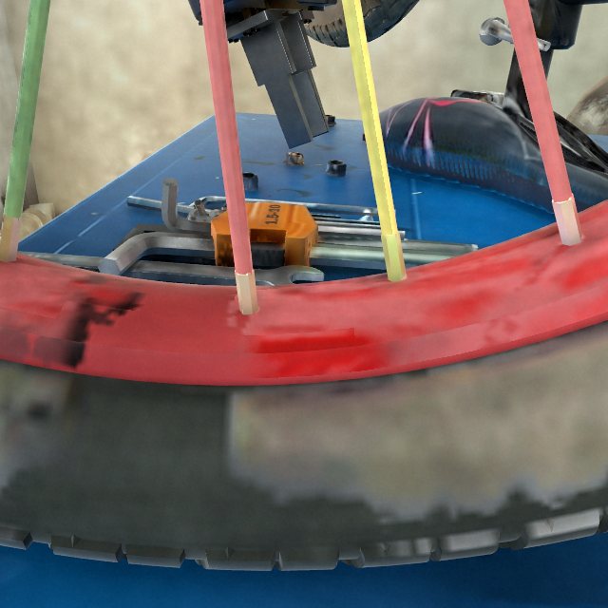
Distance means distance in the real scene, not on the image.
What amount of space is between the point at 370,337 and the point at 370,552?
0.141 ft

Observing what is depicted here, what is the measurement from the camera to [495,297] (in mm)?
108

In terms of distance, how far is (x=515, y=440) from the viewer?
105 mm

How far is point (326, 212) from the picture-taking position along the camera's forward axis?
35.6cm

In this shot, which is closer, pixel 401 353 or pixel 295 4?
pixel 401 353

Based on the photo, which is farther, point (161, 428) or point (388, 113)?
point (388, 113)

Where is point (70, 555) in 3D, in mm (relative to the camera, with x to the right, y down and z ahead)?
(-48, 52, 122)

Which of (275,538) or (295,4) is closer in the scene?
(275,538)

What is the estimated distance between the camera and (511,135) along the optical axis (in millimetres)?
381

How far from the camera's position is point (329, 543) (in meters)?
0.116

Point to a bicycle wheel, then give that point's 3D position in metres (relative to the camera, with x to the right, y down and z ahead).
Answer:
(165, 376), at (-0.027, 0.014, 0.113)

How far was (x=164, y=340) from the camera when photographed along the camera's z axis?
11.3cm

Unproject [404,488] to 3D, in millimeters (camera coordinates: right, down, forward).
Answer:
(19, 34, 109)

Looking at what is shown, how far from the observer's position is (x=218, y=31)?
0.088m

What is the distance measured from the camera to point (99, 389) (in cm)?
11.4

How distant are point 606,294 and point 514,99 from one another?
1.080ft

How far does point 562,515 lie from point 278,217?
22.0cm
